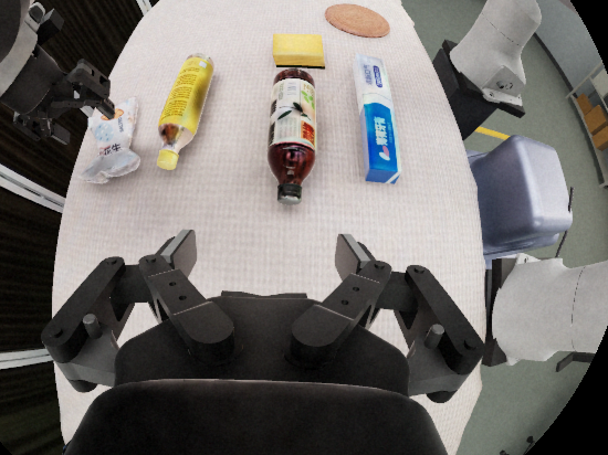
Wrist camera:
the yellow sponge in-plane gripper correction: 5.5 centimetres to the right, then 20.5 centimetres up.
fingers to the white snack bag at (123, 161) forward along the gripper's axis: 18.6 centimetres.
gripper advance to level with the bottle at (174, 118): 18.5 centimetres.
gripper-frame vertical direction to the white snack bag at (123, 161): Up.
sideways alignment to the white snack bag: 21.4 centimetres to the left.
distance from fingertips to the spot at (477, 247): 34.8 centimetres.
